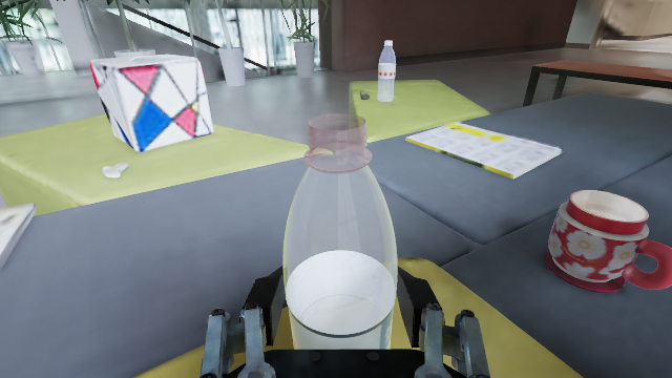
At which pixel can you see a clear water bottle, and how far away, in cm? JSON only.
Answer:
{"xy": [343, 216], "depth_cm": 14.7}

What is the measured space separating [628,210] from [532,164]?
33.1 cm

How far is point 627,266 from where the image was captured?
1.300 ft

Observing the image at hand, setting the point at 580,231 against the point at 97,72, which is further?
the point at 97,72

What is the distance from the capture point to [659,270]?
0.368 metres

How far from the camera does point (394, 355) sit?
11.4 centimetres

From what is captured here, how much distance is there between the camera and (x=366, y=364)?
11.0cm

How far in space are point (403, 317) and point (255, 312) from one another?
0.079 metres

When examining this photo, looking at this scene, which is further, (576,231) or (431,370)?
(576,231)

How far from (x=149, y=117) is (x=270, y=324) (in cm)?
83.6

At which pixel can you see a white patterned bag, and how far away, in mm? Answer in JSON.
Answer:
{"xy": [174, 112], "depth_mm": 866}

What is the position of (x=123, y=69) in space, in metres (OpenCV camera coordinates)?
(-0.486, -0.272, 0.756)

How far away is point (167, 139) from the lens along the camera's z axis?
0.873 metres

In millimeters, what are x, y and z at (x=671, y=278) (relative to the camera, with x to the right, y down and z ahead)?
(366, 98, 361)

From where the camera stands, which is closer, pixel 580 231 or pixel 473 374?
pixel 473 374

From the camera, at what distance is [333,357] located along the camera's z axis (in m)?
0.113

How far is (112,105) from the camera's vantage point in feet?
2.733

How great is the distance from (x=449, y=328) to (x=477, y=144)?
2.587 feet

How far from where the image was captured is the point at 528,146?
0.828 metres
